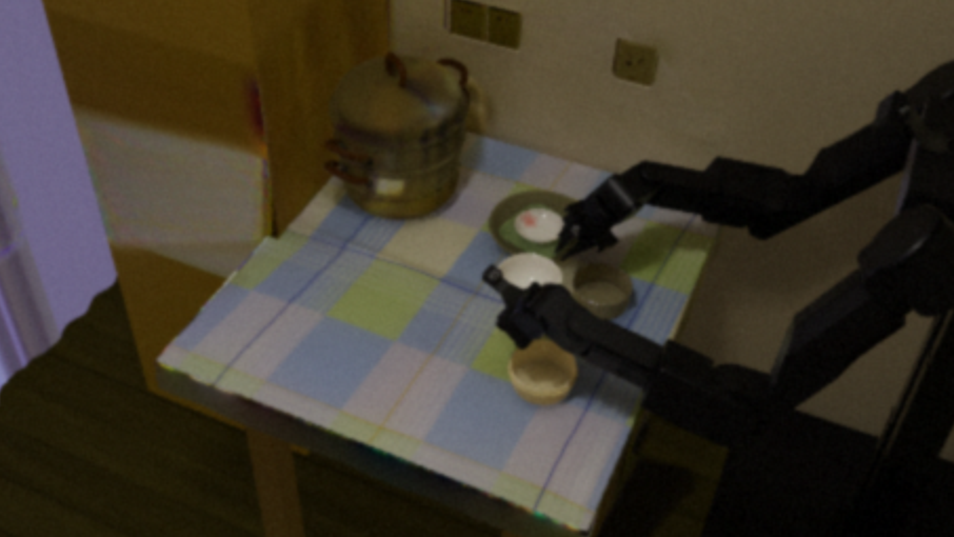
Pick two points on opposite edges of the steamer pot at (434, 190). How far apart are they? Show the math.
Physical size ≈ 23.8 cm
Edges: (345, 193), (458, 172)
Size in pixels = √((458 - 345)² + (193 - 172)²) = 115 px
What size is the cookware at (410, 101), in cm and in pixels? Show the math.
Physical size ≈ 27.7 cm
Edges: (329, 101), (467, 101)
Size in pixels = 467 - 329 = 138 px
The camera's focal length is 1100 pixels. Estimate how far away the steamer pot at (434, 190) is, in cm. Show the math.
Depth = focal length × physical size / size in pixels = 1100 × 23.8 / 115 = 227.7 cm
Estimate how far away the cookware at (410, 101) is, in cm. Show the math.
Depth = focal length × physical size / size in pixels = 1100 × 27.7 / 138 = 220.8 cm
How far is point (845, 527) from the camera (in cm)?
226.3
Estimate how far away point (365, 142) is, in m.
2.105
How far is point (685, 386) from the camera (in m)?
1.643
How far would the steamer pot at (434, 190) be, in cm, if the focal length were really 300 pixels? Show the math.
Depth = focal length × physical size / size in pixels = 300 × 23.8 / 115 = 62.1 cm
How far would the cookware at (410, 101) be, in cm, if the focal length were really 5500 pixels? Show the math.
Depth = focal length × physical size / size in pixels = 5500 × 27.7 / 138 = 1104.0 cm
